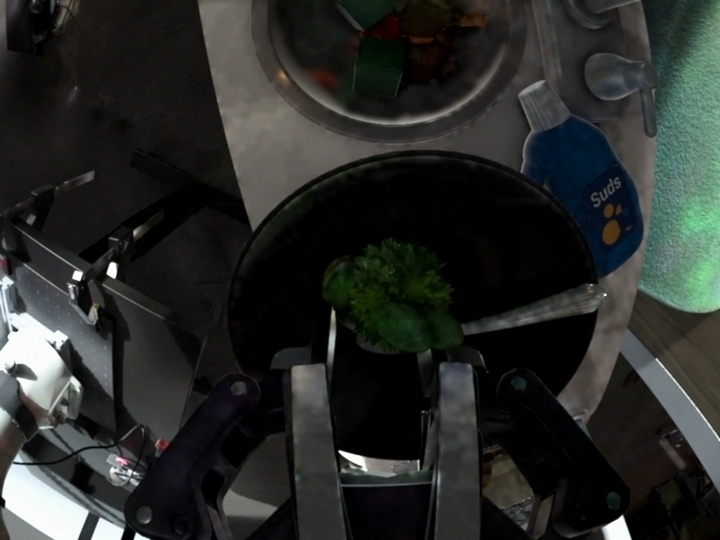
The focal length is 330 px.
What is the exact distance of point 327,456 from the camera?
68 millimetres

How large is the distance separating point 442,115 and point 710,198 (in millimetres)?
458

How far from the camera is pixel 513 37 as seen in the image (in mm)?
147

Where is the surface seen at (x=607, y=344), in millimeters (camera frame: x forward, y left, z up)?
(246, -232, -70)

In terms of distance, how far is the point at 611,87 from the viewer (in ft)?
0.397

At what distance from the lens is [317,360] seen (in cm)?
10.3

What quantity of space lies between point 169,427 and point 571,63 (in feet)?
2.415

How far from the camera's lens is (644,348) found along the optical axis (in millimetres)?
659

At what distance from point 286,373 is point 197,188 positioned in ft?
3.163

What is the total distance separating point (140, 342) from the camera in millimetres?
409

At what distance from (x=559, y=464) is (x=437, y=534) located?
0.144ft

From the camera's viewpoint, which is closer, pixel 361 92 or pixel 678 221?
pixel 361 92

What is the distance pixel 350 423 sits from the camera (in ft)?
0.619

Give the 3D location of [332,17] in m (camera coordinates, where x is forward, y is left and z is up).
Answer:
(0.192, 0.020, 0.184)

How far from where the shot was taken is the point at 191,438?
7.4 cm

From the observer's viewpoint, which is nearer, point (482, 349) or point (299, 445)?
point (299, 445)

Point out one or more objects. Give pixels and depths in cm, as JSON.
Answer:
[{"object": "spoon", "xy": [580, 301], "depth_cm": 11.9}, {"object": "dark green block", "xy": [378, 60], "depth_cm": 18.0}]
